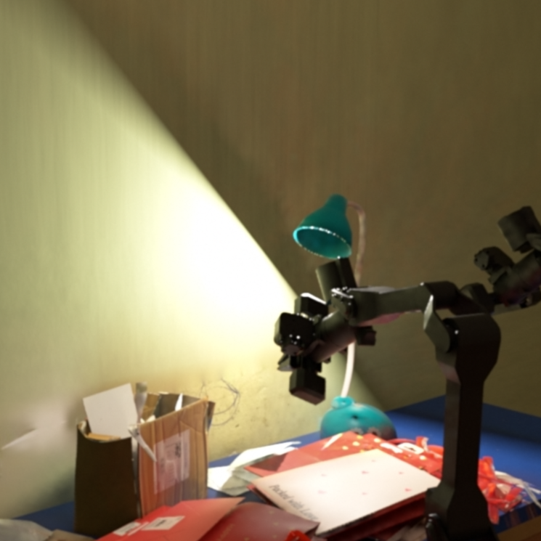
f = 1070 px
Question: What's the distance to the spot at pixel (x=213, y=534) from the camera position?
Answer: Somewhere near 1.5 meters.

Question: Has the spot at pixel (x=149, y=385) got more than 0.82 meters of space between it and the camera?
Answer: yes

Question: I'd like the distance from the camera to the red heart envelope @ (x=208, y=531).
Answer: 1.5 meters or so.

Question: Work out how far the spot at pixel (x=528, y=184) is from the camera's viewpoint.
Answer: Roughly 2.6 meters.

